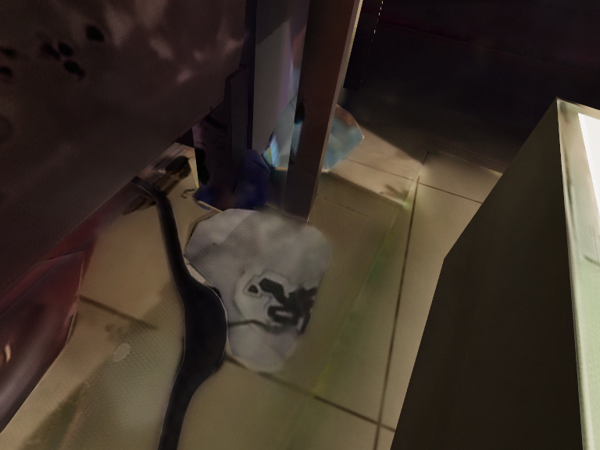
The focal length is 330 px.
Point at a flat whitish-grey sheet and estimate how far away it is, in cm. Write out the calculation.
Location: (244, 248)
Opposite edges: (187, 259), (314, 302)
Size in the image = √((314 - 187)² + (302 - 259)²) = 134 px
Real size ≈ 16.9 cm
Distance = focal length · real size / size in the image = 330 · 16.9 / 134 = 41.6 cm
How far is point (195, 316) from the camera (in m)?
0.37
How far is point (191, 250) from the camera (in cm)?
43.3
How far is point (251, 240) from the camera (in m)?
0.45
